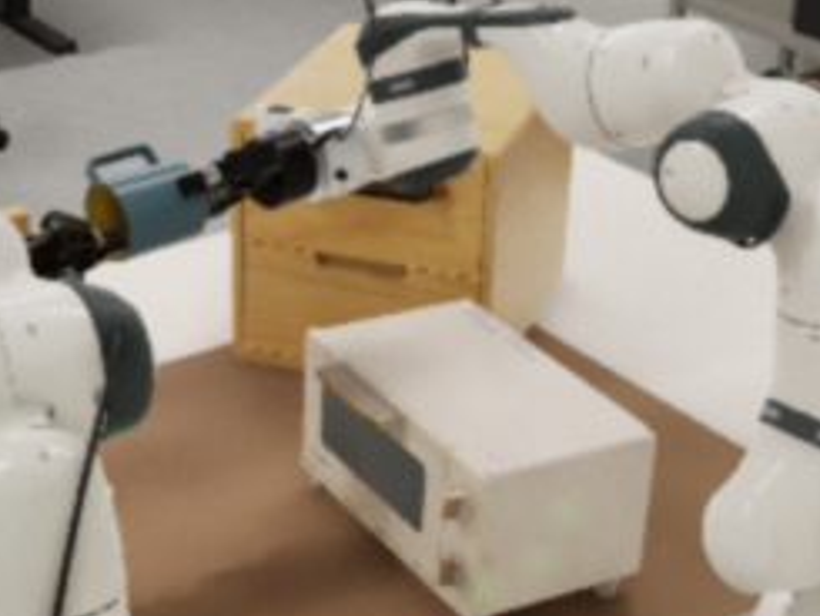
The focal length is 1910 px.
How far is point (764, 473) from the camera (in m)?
1.641
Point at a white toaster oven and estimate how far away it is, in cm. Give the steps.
Pixel: (527, 436)
Edges: (345, 324), (615, 583)
Size in the image = sqrt((615 - 345)^2 + (583 - 324)^2) = 374 px
Physical size ≈ 40.9 cm
Depth = focal length * physical size / size in the image = 1910 * 40.9 / 374 = 208.9 cm
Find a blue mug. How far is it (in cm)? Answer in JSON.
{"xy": [155, 225], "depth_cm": 181.4}
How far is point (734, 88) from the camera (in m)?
1.642
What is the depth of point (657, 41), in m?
1.654
